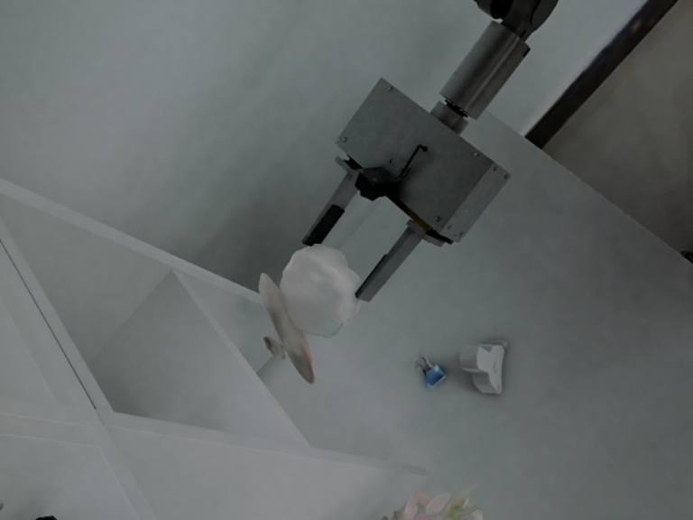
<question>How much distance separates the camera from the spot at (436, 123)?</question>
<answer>29.6 inches</answer>
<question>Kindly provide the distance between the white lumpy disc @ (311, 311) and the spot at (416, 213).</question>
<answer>6.0 inches</answer>
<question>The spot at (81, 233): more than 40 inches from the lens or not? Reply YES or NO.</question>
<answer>NO</answer>
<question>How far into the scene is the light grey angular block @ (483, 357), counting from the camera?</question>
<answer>32.6 inches</answer>
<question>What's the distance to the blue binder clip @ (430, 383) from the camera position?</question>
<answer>35.9 inches</answer>
